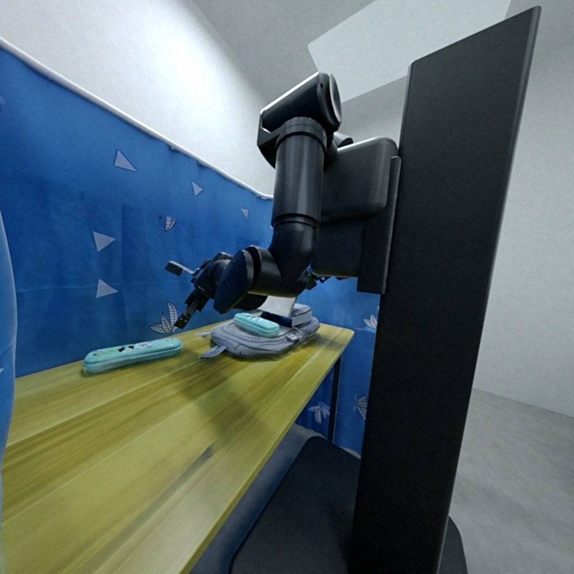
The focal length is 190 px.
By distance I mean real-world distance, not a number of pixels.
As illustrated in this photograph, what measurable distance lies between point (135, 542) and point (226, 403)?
0.21 metres

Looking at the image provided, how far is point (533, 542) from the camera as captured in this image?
2.511 ft

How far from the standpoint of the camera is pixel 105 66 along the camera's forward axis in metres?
1.01

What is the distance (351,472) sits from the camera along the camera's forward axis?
77.6 centimetres

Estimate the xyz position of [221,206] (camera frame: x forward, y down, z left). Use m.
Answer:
(0.912, -0.391, 0.318)

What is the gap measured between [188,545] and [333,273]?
1.575 feet

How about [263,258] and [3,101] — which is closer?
[263,258]

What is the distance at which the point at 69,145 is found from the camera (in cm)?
48.6

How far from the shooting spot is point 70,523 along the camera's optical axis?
213mm

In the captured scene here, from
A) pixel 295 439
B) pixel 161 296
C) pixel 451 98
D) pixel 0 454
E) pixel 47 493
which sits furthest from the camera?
pixel 295 439

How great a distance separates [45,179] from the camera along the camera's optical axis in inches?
17.81

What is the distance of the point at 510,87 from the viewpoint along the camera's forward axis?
0.31 m

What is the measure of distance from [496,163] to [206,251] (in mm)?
904

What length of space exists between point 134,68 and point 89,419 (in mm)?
1779

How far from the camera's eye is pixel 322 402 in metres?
1.14

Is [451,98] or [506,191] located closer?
[506,191]

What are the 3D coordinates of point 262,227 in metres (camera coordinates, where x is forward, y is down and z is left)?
(1.175, -0.368, 0.152)

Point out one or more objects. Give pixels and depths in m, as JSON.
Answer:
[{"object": "grey backpack", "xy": [231, 345], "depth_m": 0.621}, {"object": "mint-green floral pencil case", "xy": [151, 348], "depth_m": 0.552}]
